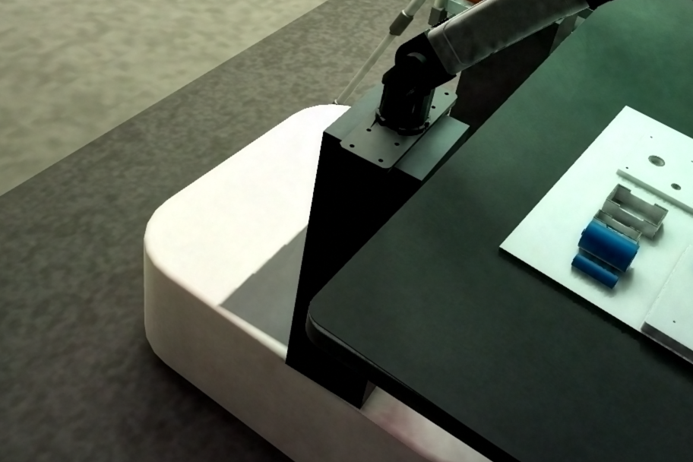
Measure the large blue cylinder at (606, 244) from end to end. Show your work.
Real size: about 6.0 cm
Opposite edges: (582, 231), (632, 259)
Apparent size = sqrt((632 - 582)^2 + (259 - 231)^2) = 57 px
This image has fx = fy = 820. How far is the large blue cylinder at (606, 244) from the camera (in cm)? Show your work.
Distance = focal length * real size / apparent size = 820 * 6.0 / 57 = 86.3 cm
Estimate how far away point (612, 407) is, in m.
0.759
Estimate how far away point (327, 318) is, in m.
0.781
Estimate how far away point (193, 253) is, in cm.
144.3
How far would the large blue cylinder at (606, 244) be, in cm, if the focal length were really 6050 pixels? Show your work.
Distance = focal length * real size / apparent size = 6050 * 6.0 / 57 = 636.8 cm
